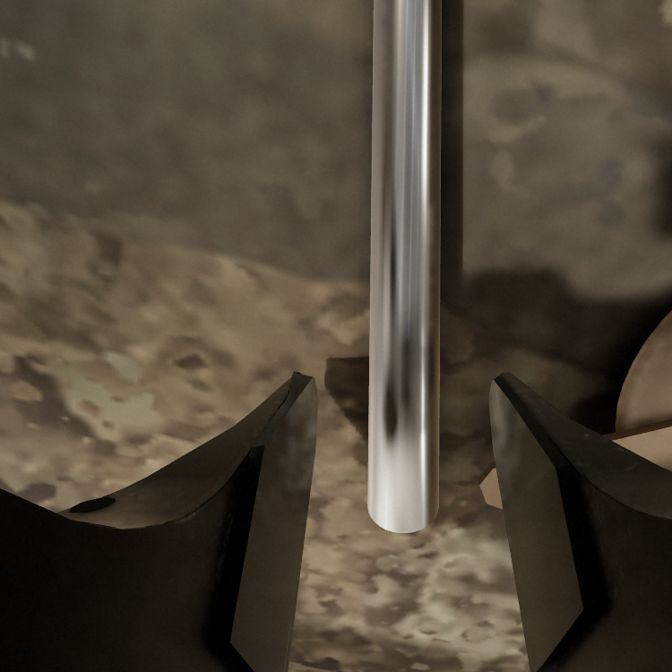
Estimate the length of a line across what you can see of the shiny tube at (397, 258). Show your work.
Physical size: about 1.5 cm
Endpoints: (371, 258), (439, 258)
Size in pixels = 439 - 371 = 68 px
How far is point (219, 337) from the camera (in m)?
0.155
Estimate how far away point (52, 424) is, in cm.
17.0
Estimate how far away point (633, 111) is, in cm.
12.4
